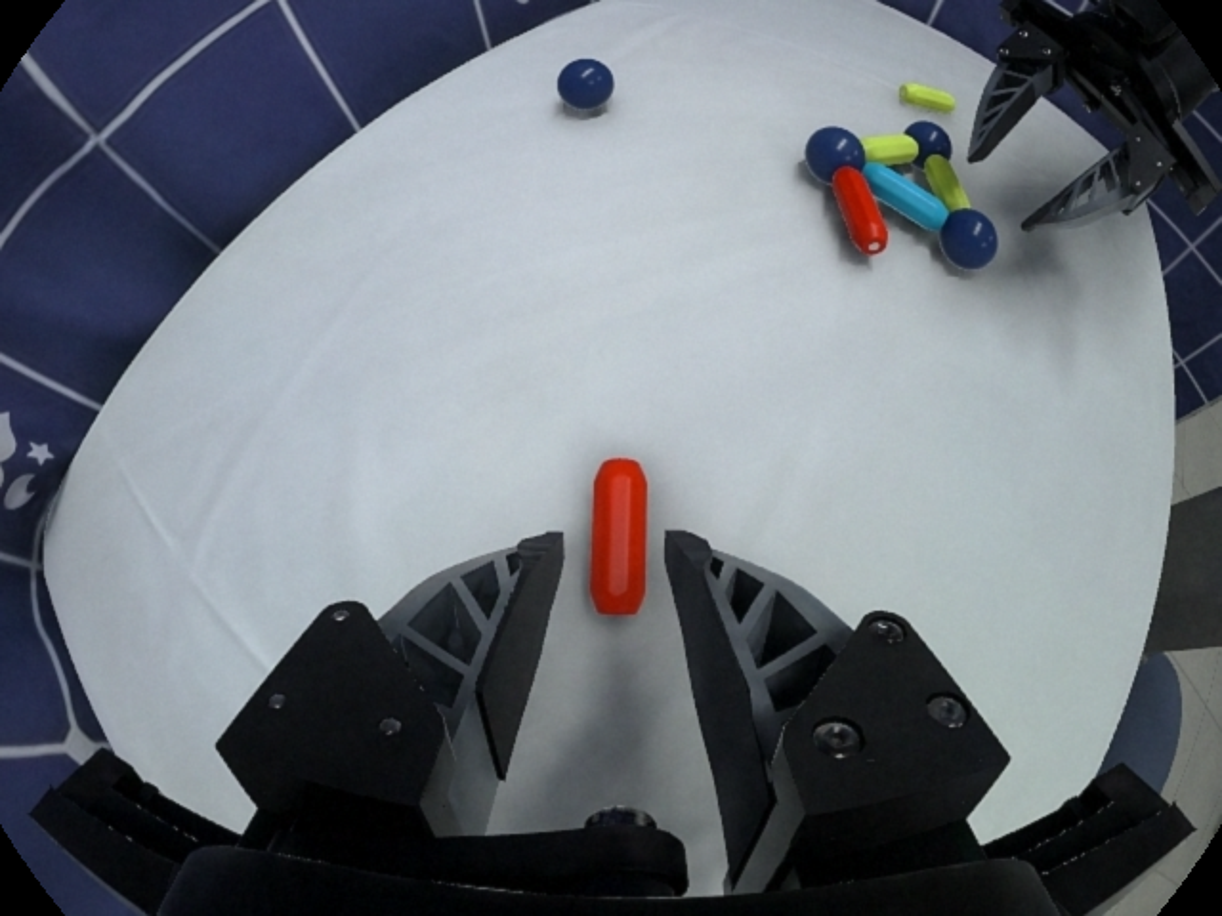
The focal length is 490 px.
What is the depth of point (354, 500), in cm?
17.9
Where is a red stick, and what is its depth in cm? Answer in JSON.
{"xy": [619, 535], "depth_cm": 15.4}
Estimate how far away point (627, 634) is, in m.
0.16
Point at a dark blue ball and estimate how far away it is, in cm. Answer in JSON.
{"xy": [573, 81], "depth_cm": 22.5}
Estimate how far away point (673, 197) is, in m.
0.22
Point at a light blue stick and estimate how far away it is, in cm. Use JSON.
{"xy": [934, 212], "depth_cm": 19.4}
